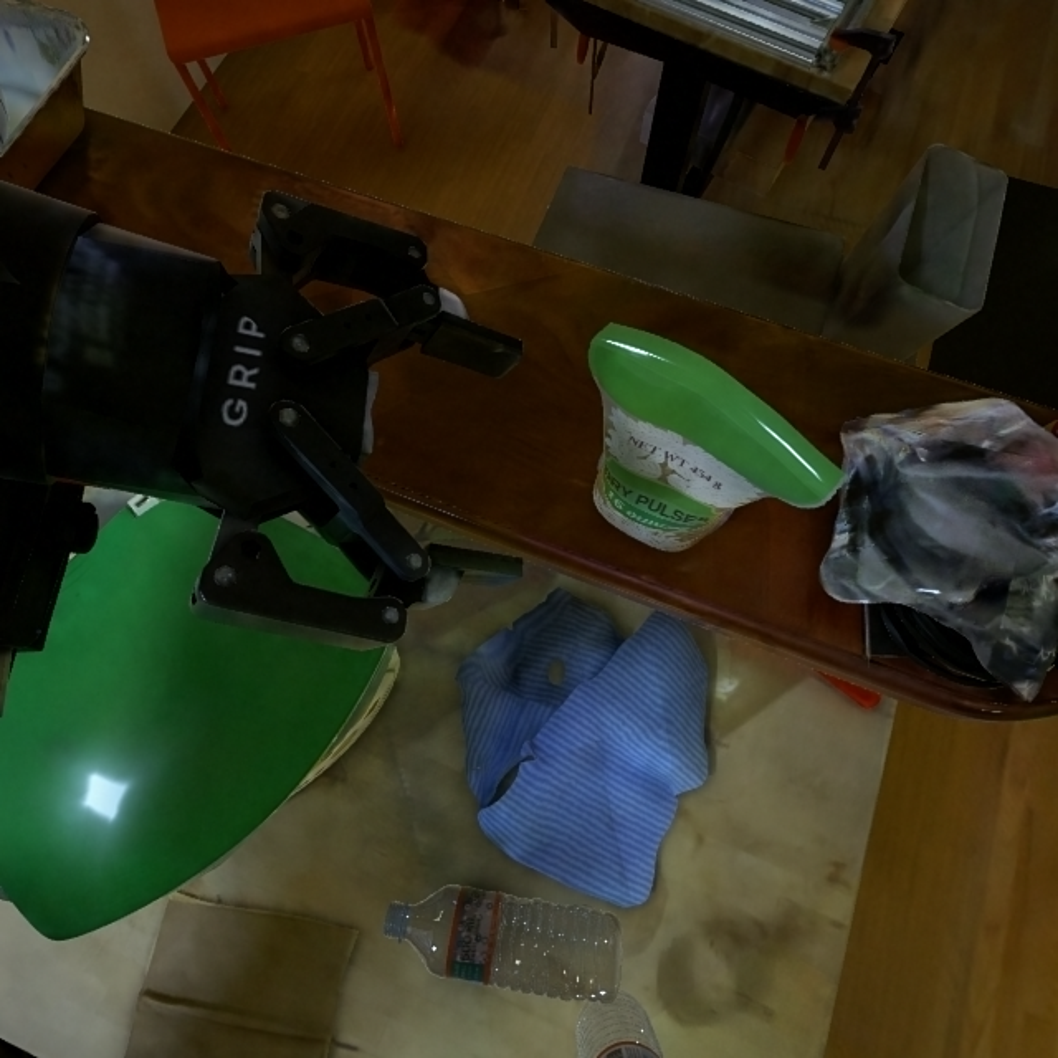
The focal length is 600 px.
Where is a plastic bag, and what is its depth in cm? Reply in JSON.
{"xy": [906, 519], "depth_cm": 40.7}
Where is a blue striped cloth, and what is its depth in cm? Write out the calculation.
Position in the image: (625, 706)
Edge pixels: (458, 671), (695, 788)
Apparent size = sqrt((695 - 458)^2 + (788 - 671)^2) = 264 px
Physical size ≈ 24.3 cm
Distance = focal length * physical size / apparent size = 600 * 24.3 / 264 = 55.2 cm
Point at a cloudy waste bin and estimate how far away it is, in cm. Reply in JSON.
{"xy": [951, 247], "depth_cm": 107.7}
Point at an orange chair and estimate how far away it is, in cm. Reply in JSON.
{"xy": [257, 25], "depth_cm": 152.7}
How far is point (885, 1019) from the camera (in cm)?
125.9
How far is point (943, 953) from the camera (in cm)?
129.3
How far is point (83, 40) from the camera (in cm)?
53.8
